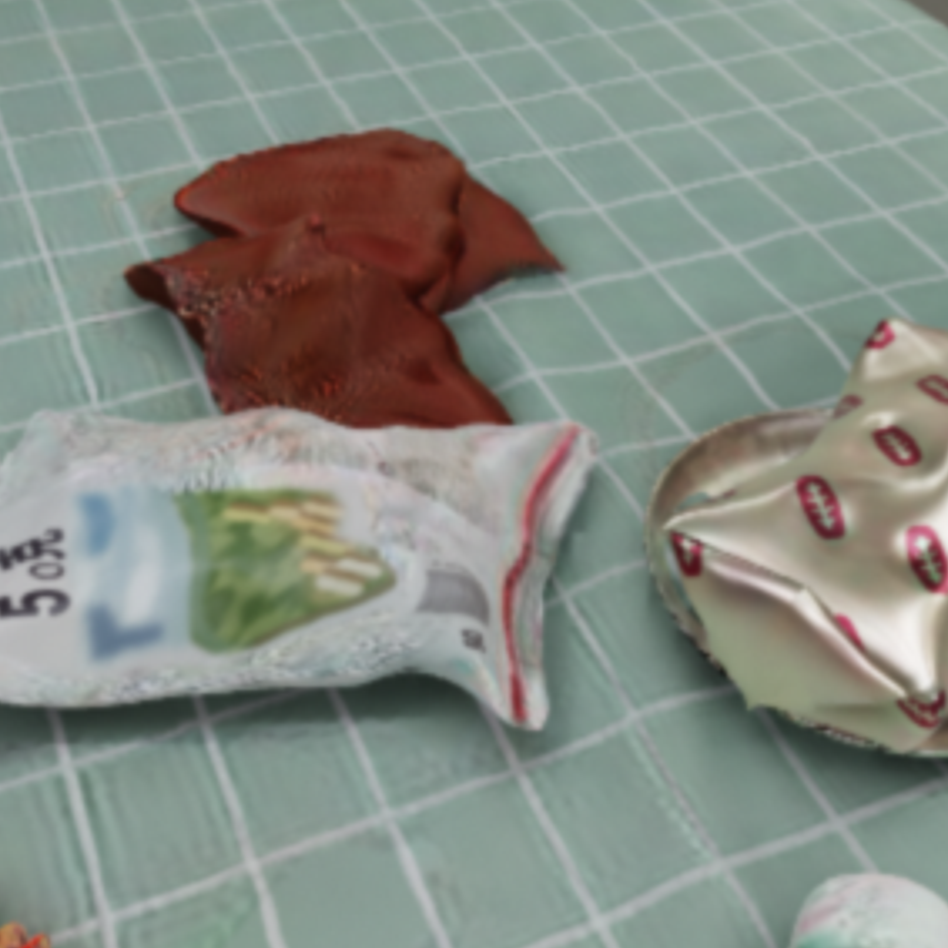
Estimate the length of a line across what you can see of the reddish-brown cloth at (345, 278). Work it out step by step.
True span ≈ 16.1 cm
Opposite edges: (124, 278), (532, 278)
Span in pixels = 532 - 124 = 408 px
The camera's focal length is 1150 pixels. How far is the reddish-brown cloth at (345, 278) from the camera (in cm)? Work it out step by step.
Depth = focal length · true span / span in pixels = 1150 · 16.1 / 408 = 45.4 cm
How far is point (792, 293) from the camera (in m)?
0.47
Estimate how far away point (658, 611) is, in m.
0.35
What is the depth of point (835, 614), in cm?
29.5
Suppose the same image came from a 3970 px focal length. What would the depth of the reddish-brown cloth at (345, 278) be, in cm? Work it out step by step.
Depth = focal length · true span / span in pixels = 3970 · 16.1 / 408 = 156.7 cm
